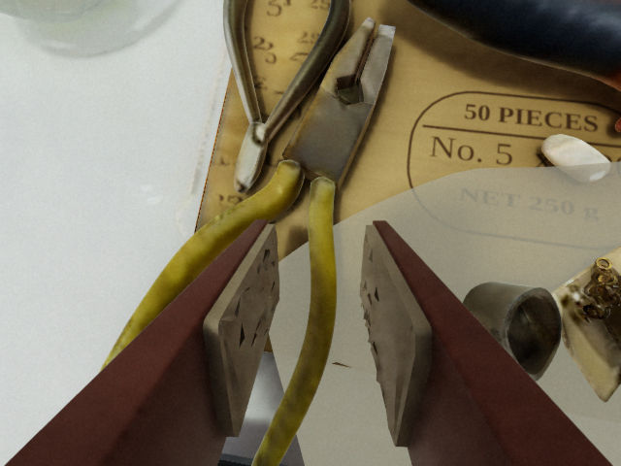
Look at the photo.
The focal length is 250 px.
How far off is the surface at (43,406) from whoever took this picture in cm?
12 cm
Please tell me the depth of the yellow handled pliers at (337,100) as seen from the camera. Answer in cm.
8 cm
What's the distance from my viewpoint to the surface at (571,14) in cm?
6 cm
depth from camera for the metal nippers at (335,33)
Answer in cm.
9 cm
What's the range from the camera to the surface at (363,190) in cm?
9 cm
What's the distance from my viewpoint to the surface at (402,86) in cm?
9 cm
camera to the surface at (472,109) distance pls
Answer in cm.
9 cm
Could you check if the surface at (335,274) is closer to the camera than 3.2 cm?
no
